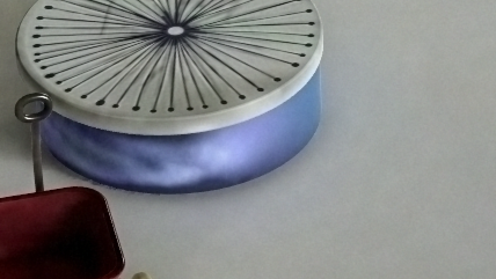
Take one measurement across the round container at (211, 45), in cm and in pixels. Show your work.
Actual size ≈ 10.2 cm
Edges: (15, 44), (323, 44)
Size in the image = 323 − 15 = 308 px
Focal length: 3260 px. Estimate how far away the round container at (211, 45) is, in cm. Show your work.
Distance = focal length × actual size / size in the image = 3260 × 10.2 / 308 = 108.0 cm
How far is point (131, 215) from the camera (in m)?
1.051
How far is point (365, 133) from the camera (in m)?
1.084
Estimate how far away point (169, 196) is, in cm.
106.0
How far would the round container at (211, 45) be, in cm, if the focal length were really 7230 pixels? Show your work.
Distance = focal length × actual size / size in the image = 7230 × 10.2 / 308 = 239.4 cm
